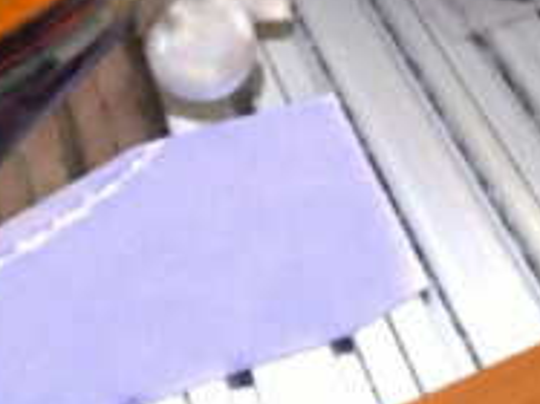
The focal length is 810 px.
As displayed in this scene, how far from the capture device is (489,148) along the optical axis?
386 mm

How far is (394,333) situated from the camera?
0.342m

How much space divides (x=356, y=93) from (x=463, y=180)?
0.075m

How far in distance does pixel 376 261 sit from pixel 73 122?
18.5 centimetres

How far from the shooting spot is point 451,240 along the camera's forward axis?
36.0 cm

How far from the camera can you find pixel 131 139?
409 mm

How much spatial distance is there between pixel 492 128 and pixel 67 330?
220mm

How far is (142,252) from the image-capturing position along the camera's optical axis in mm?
369

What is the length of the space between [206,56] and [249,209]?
0.075 m

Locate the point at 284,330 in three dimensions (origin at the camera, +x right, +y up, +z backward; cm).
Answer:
(0.7, -5.4, -34.2)

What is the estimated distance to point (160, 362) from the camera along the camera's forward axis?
1.114 ft

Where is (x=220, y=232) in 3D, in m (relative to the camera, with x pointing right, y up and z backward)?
(-0.022, -0.014, -0.371)

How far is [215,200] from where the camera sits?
38.1cm

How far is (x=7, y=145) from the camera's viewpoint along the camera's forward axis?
14.09 inches

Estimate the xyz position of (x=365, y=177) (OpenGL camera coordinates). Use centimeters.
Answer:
(4.6, 1.2, -38.1)

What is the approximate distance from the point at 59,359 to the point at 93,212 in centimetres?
7.2

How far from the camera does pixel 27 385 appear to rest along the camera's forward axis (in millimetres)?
340
